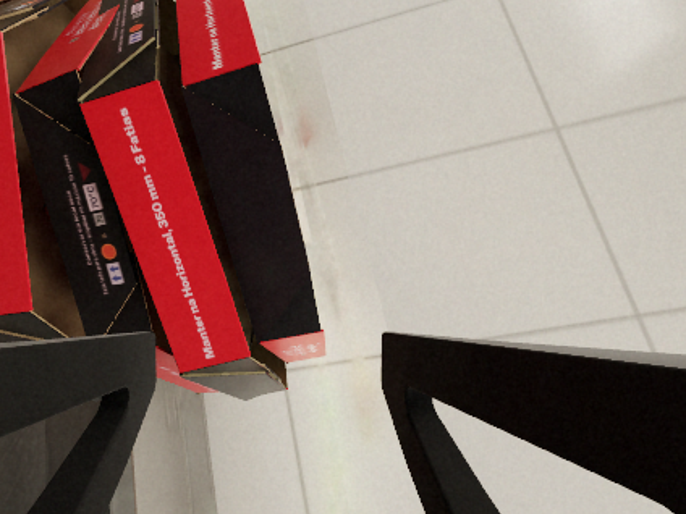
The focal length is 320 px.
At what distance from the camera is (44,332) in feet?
0.499

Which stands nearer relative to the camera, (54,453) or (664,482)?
(664,482)

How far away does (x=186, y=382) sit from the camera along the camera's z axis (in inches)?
9.76

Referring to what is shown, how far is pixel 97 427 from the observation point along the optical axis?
0.058 metres

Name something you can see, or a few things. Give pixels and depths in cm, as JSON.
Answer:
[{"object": "pizza box", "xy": [225, 28], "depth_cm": 13.8}]

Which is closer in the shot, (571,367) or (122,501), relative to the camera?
(571,367)

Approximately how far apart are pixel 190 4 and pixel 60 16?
17.5cm

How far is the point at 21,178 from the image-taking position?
0.532 feet

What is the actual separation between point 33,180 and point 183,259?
5.82 inches

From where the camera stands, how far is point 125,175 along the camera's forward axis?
0.127m

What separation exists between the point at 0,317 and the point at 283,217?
15.5cm

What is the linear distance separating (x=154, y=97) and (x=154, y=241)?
6.8 centimetres

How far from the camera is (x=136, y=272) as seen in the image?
0.152 metres

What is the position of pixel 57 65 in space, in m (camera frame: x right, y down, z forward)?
(-0.151, -0.101, 0.123)

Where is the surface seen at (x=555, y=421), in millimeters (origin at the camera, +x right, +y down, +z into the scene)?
(19, 15, 41)

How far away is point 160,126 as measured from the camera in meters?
0.124

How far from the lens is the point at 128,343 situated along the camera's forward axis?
6.0cm

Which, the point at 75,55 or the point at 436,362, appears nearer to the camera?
the point at 436,362
